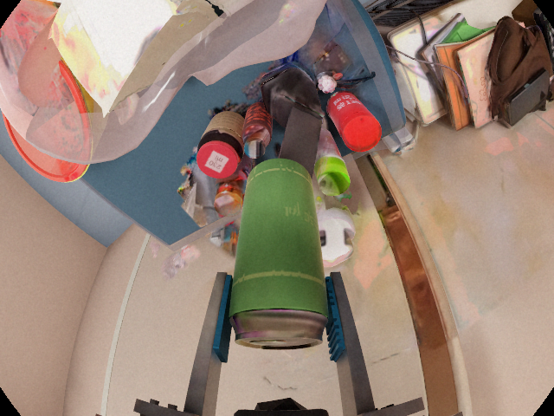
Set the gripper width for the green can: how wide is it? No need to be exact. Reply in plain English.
The real width of the green can is roughly 2in.
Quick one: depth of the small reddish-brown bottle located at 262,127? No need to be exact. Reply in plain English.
Looking through the camera, the small reddish-brown bottle located at 262,127 is about 10in away.
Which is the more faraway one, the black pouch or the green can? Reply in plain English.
Between the black pouch and the green can, the more distant from the lens is the black pouch.
